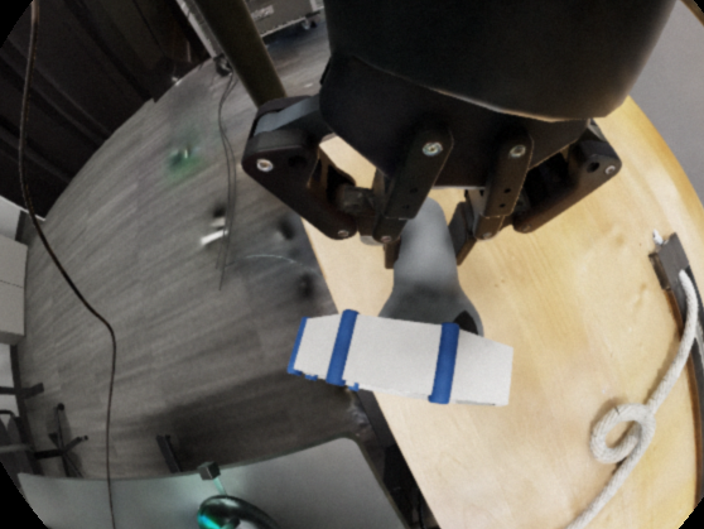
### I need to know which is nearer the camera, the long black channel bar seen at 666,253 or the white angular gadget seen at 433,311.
The white angular gadget

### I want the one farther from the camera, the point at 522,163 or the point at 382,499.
The point at 382,499

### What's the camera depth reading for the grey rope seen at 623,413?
162 millimeters

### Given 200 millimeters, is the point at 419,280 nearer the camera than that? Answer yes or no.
Yes

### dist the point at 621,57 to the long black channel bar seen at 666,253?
386 millimeters

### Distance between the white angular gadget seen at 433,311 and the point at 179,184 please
1562 millimeters

